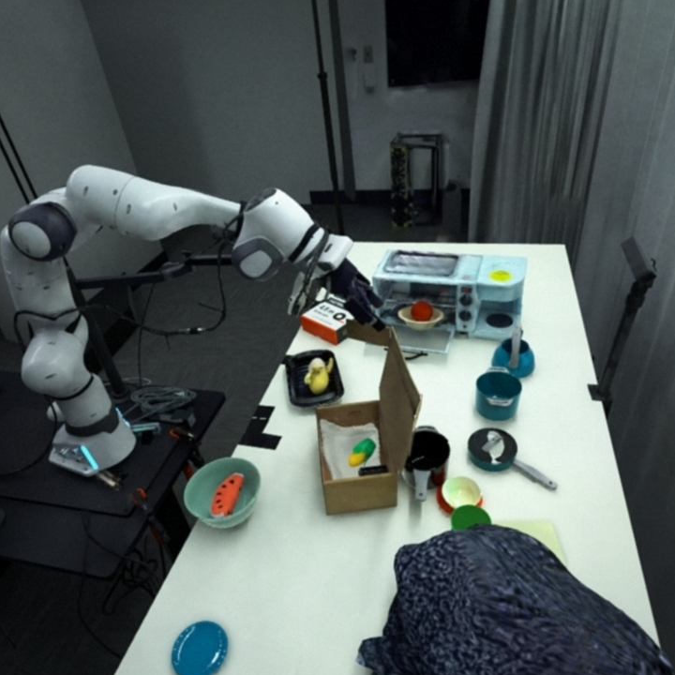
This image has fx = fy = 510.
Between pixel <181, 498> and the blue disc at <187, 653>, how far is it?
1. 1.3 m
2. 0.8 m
1

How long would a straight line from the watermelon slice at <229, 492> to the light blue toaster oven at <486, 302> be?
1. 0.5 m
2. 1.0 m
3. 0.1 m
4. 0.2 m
2

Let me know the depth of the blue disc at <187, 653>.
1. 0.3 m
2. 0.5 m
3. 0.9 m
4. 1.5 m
3

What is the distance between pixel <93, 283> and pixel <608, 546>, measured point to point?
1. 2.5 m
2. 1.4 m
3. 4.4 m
2

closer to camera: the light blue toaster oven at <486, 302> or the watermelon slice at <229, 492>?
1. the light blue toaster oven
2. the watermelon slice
2

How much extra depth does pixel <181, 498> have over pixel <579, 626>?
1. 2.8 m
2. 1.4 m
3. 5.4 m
2

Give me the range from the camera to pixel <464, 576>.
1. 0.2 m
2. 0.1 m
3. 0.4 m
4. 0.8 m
4

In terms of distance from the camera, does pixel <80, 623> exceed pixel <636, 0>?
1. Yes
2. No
2

